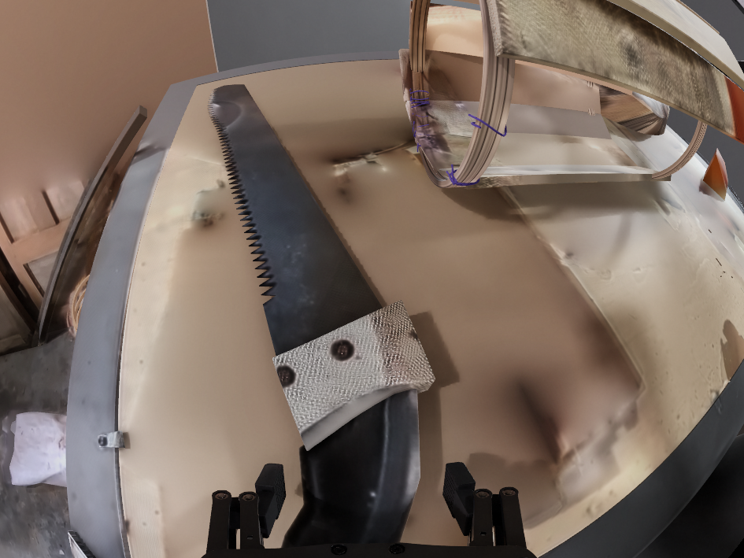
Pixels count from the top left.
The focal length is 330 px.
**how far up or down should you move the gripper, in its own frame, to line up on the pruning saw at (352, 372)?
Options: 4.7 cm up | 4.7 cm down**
4.7 cm up

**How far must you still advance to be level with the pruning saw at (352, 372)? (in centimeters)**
2.3 cm

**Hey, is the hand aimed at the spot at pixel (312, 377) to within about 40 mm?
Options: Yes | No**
No

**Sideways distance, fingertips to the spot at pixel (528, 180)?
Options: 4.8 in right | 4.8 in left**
4.8 in right

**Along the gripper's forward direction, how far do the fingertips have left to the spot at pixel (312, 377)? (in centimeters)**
2.2 cm

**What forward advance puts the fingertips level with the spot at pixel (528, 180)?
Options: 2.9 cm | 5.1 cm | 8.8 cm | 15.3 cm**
8.8 cm

